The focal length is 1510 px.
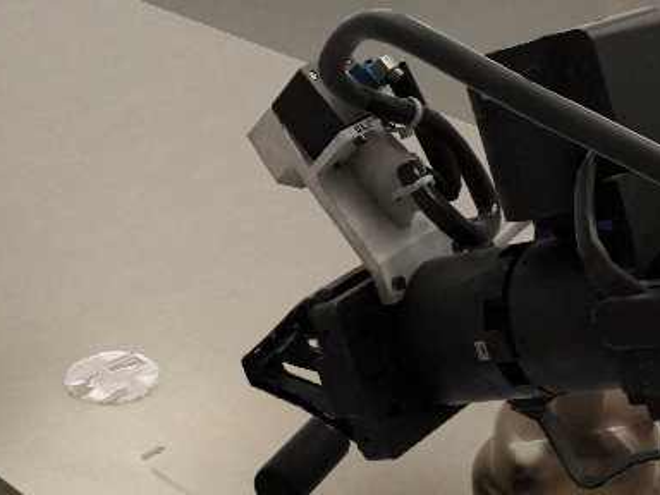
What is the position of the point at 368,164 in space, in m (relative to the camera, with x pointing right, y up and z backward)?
(0.015, 0.032, -0.577)

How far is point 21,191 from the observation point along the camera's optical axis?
1.601 m

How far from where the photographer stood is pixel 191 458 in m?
1.177

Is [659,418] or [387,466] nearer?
[659,418]

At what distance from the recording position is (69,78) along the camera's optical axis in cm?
189.4

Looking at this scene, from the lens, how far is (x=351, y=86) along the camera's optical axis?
0.527 meters

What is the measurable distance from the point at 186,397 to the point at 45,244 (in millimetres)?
317

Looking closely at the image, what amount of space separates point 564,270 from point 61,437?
756 mm

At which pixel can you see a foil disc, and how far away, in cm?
(140, 377), 127.5 cm

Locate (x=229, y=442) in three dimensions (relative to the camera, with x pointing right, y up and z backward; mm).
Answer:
(-79, -154, -1197)

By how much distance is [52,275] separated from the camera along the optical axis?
143.7 centimetres

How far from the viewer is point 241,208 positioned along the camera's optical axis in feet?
5.158

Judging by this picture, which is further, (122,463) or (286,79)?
(286,79)

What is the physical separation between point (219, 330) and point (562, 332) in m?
0.856

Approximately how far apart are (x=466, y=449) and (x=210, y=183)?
21.49 inches

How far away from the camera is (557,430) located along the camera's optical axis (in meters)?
0.577

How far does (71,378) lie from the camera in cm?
127.2

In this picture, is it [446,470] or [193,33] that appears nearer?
[446,470]
